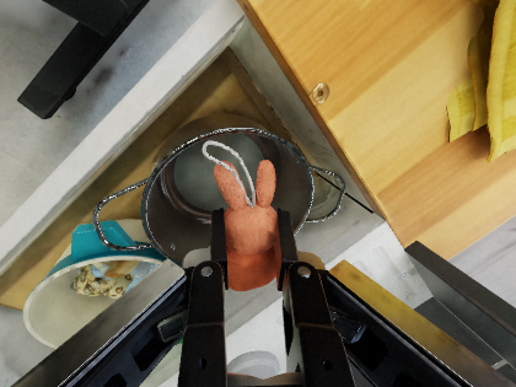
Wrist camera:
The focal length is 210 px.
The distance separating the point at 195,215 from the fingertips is four inches.
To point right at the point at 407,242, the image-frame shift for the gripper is down.
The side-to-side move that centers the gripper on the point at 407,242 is five inches right.
